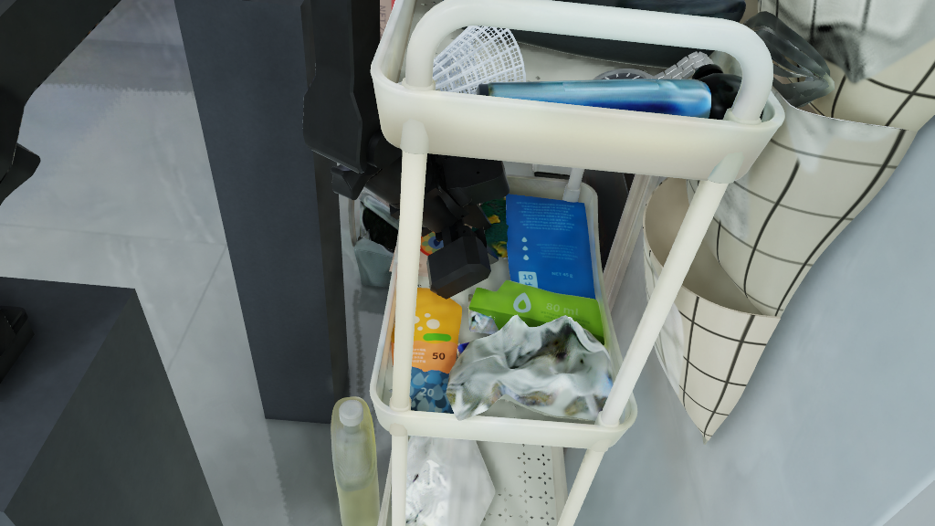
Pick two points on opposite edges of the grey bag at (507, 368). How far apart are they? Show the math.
True size ~ 15.0 cm
Edge pixels: (452, 368), (611, 368)
Apparent size = 611 - 452 = 159 px
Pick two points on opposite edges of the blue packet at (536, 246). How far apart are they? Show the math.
True size ~ 10.1 cm
Edge pixels: (506, 247), (589, 245)
Apparent size = sqrt((589 - 506)**2 + (247 - 245)**2) = 83 px
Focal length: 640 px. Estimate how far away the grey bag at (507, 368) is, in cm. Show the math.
Distance from the camera = focal length * true size / apparent size = 640 * 15.0 / 159 = 60.4 cm
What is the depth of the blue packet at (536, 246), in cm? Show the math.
Distance from the camera = focal length * true size / apparent size = 640 * 10.1 / 83 = 77.9 cm
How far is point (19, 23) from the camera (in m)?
0.275
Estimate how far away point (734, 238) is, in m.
0.452
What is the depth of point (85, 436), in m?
0.347
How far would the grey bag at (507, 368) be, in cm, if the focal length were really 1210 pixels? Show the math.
Distance from the camera = focal length * true size / apparent size = 1210 * 15.0 / 159 = 114.2 cm
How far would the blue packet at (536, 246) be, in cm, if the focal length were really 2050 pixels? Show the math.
Distance from the camera = focal length * true size / apparent size = 2050 * 10.1 / 83 = 249.5 cm
